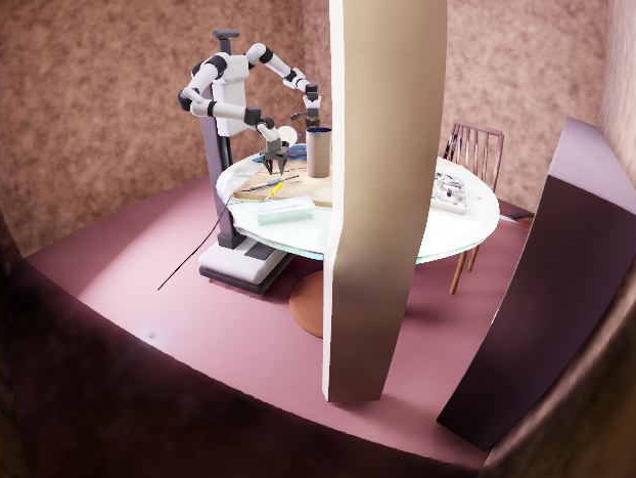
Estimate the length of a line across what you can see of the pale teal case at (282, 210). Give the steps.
Physical span ≈ 19.7 cm
Edges: (256, 214), (314, 207)
Span in pixels = √((314 − 256)² + (214 − 207)²) = 58 px
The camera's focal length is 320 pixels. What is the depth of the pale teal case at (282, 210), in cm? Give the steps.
Distance from the camera = focal length × physical span ÷ span in pixels = 320 × 19.7 ÷ 58 = 108.7 cm
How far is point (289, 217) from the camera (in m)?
1.069
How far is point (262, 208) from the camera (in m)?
1.077
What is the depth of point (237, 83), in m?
1.413
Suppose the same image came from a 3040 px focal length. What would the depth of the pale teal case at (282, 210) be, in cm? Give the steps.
Distance from the camera = focal length × physical span ÷ span in pixels = 3040 × 19.7 ÷ 58 = 1032.6 cm
